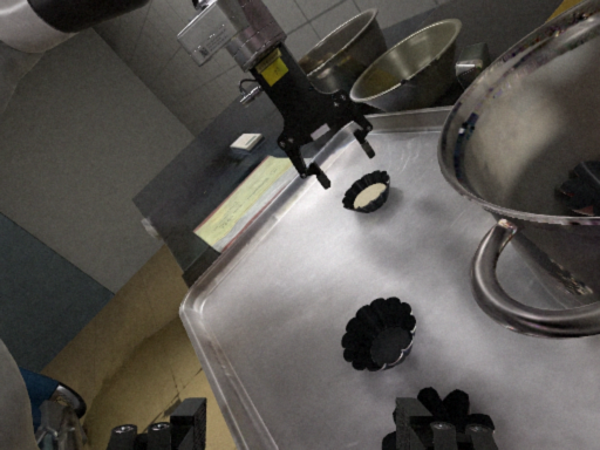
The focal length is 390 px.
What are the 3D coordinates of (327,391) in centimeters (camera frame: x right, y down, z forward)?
(2.2, 13.5, 31.8)

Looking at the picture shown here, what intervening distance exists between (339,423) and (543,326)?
192 millimetres

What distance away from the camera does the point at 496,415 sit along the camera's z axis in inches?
8.99

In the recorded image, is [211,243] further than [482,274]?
Yes

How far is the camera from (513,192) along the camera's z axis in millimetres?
282

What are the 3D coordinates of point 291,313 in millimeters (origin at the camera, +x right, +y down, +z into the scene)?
(-9, 95, 422)

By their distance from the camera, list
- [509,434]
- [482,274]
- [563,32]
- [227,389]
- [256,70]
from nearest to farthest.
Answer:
[482,274], [509,434], [563,32], [227,389], [256,70]

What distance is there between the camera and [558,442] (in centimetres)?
20.2

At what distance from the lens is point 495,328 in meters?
0.265

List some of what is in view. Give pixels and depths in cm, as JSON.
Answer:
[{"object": "steel bowl", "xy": [420, 53], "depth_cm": 61.5}, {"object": "small white box", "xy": [241, 143], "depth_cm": 107.3}, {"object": "black flower mold", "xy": [376, 179], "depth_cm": 47.9}]

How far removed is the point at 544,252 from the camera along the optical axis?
7.55 inches

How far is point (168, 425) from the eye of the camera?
11.9 cm

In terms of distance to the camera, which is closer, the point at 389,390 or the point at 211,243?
the point at 389,390

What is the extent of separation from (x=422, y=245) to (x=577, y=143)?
143 mm

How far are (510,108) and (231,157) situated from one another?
91.7 cm

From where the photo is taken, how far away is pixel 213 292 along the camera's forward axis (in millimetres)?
577

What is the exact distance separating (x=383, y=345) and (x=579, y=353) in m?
0.131

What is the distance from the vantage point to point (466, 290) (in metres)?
0.301
